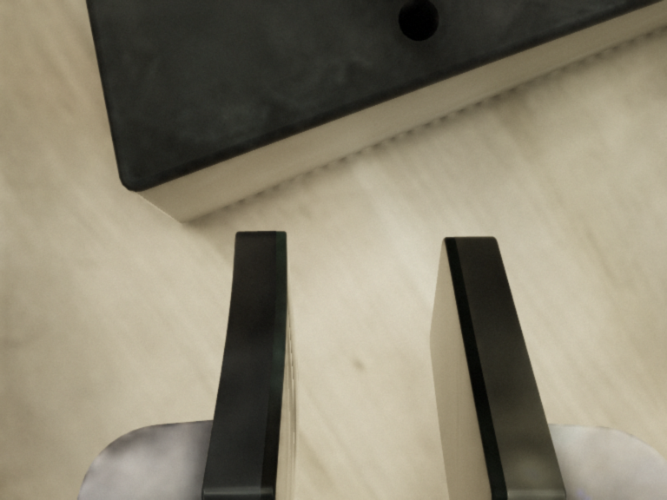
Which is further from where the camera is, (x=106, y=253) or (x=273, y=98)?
(x=106, y=253)

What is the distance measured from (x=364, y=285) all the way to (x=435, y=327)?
9.6 cm

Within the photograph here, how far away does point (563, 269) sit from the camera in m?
0.19

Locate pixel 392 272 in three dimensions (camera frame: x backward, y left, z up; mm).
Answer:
(-189, -17, -6)

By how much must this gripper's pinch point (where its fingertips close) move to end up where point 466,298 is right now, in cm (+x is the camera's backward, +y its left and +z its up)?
(1.7, -1.1, 0.0)

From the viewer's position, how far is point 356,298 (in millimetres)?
191

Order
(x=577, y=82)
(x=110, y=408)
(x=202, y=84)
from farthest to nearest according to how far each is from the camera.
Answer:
(x=110, y=408) → (x=577, y=82) → (x=202, y=84)

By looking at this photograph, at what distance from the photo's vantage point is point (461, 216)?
186 mm

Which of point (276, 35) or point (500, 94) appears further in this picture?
point (500, 94)

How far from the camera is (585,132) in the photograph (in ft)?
0.59

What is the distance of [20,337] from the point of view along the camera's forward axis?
0.643 ft

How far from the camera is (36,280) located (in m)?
0.19

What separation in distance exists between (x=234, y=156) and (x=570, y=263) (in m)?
0.10

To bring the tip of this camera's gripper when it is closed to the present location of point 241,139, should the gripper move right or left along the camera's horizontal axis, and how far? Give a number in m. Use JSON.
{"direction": "left", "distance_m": 0.024}

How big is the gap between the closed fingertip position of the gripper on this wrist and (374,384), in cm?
10.5

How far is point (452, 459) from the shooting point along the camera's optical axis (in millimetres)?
82

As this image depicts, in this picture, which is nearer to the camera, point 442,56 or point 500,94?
point 442,56

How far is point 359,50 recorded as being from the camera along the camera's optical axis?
0.14 metres

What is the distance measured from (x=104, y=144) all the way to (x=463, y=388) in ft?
0.47

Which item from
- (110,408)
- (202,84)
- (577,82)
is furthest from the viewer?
(110,408)

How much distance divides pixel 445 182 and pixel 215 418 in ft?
0.43

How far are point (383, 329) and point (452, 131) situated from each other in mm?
58

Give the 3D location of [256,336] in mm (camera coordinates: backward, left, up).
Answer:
(-75, 8, -10)

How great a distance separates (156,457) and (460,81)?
4.45 inches

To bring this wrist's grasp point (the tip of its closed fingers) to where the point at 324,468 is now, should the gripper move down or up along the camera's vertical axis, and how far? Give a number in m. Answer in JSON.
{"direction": "down", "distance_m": 0.059}

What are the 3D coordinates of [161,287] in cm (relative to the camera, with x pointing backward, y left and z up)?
(-19.2, 4.9, -1.1)

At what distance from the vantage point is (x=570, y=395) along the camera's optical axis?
0.638 feet
